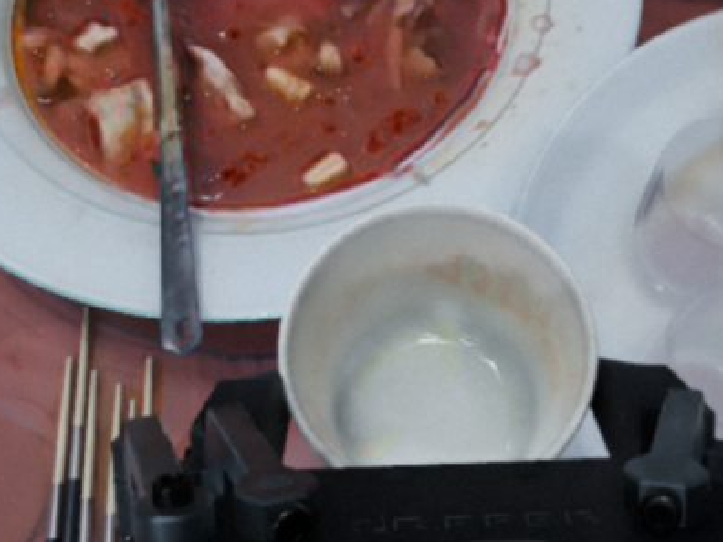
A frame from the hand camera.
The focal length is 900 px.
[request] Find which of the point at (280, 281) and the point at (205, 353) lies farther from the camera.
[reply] point at (205, 353)
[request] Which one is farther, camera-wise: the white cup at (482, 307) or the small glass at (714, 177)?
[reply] small glass
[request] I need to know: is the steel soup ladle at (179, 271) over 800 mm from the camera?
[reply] nope
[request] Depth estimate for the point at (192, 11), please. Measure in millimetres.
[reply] 475
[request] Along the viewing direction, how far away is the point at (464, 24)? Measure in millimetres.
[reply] 465
